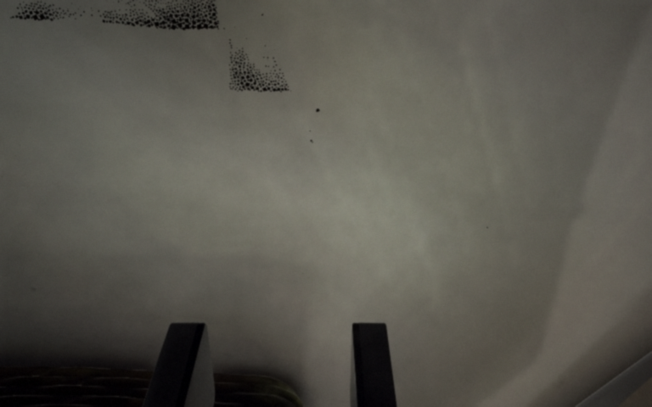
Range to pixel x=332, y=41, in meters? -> 0.19
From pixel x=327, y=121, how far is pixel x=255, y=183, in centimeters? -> 3
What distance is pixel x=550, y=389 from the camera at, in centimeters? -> 27
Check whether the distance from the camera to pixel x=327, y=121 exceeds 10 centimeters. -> Yep.
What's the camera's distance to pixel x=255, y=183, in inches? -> 8
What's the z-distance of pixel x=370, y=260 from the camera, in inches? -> 9
